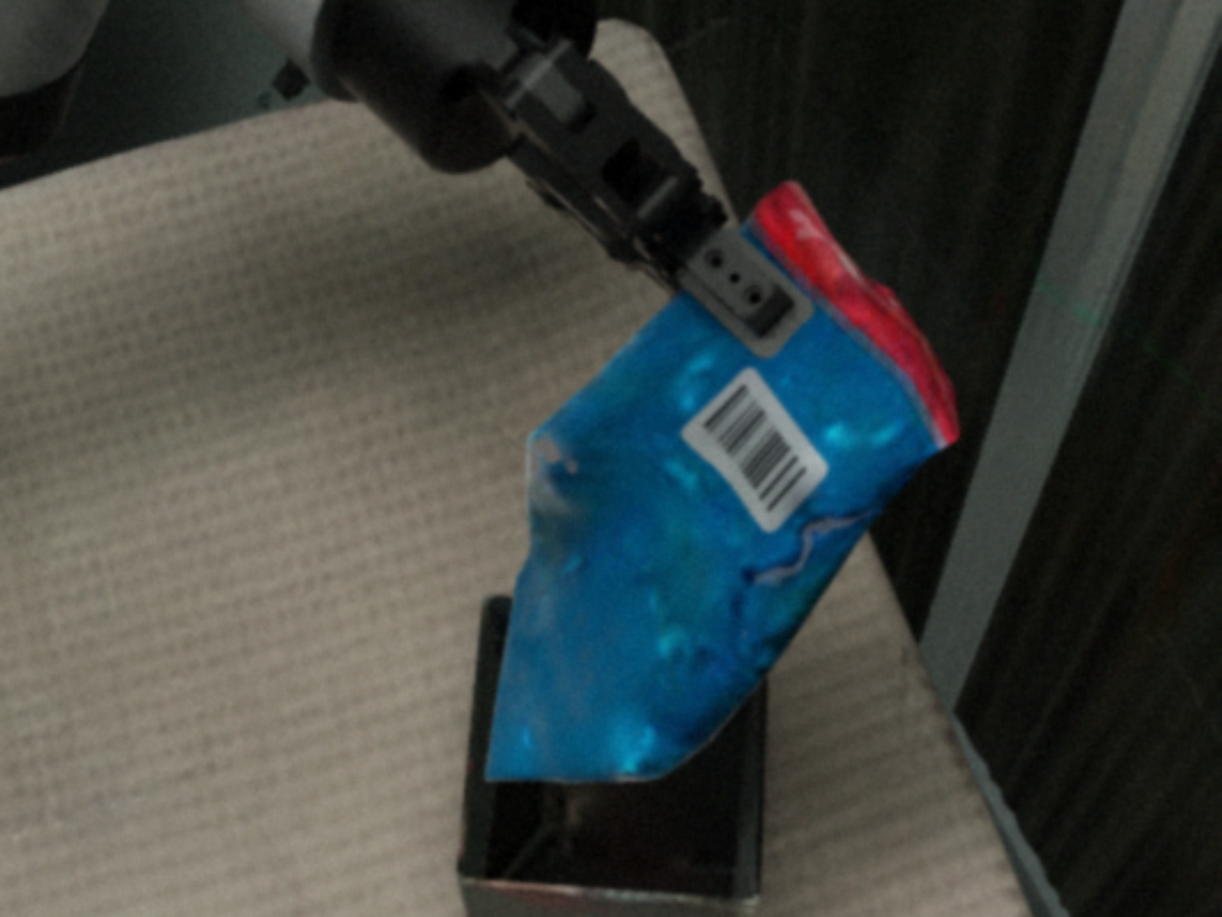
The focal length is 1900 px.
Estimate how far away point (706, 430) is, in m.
0.55
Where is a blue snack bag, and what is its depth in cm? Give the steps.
Location: (625, 612)
Opposite edges: (489, 741), (880, 285)
Size in the image = √((880 − 489)² + (741 − 285)²) = 601 px
Physical size ≈ 18.9 cm
Depth = focal length × physical size ÷ size in the image = 1900 × 18.9 ÷ 601 = 59.8 cm
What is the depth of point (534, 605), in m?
0.62
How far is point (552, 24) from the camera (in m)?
0.58
